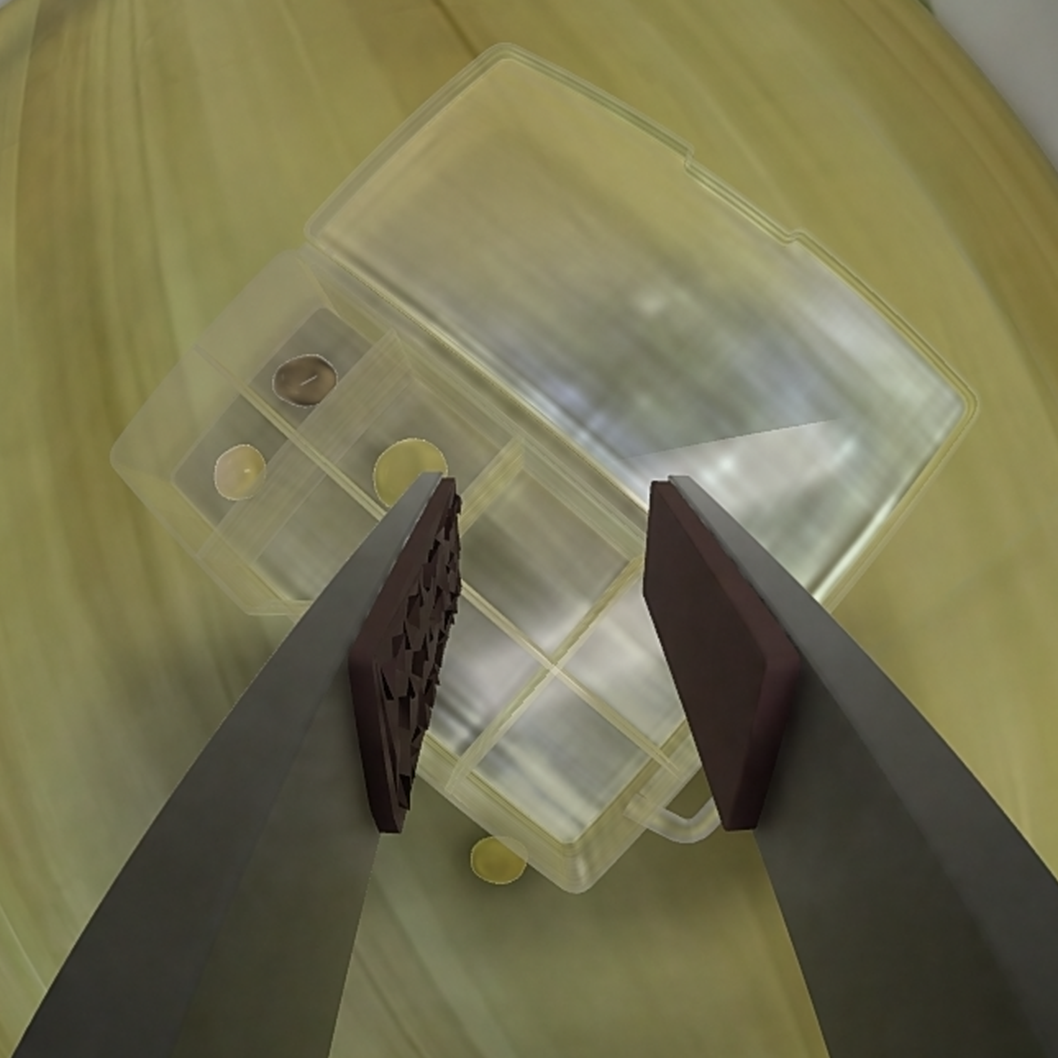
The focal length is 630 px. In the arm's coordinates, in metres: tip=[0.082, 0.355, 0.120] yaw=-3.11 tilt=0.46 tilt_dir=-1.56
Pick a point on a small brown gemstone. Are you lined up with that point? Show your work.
Small brown gemstone: pixel (320, 374)
Going straight down, the gripper lands at: (546, 559)
Offset right in the image ≈ -0.053 m
Offset up in the image ≈ 0.042 m
Image right, in the arm's axes = (cos(yaw), sin(yaw)) = (cos(-3.11), sin(-3.11)) = (-1.000, -0.032)
Image up, in the arm's axes = (-sin(yaw), cos(yaw)) = (0.032, -1.000)
Move = offset right · image right + offset up · image up = -0.053 · (-1.000, -0.032) + 0.042 · (0.032, -1.000) = (0.054, -0.040) m
Target = tip + move = (0.082, 0.355) + (0.054, -0.040) = (0.136, 0.315) m
Length of the move = √(0.054² + (-0.040)²) = 0.067 m
Lined up (within 0.02 m)? 0.067 ≥ 0.02, so no
